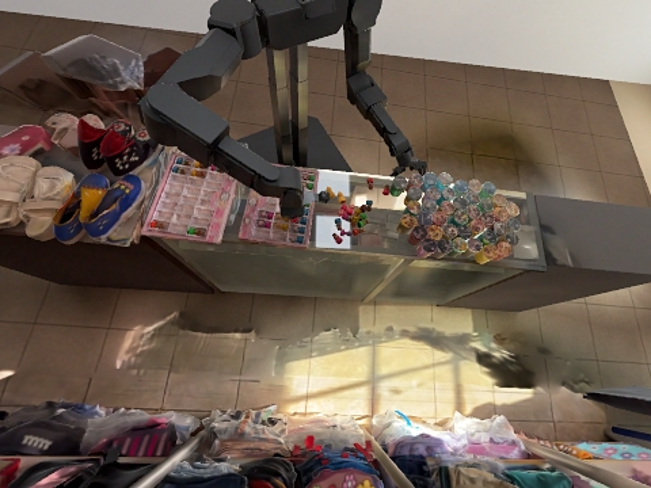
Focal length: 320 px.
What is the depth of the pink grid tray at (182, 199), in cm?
96.8
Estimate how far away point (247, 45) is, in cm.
89.9
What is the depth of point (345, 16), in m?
0.999
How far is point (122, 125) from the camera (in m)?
1.035
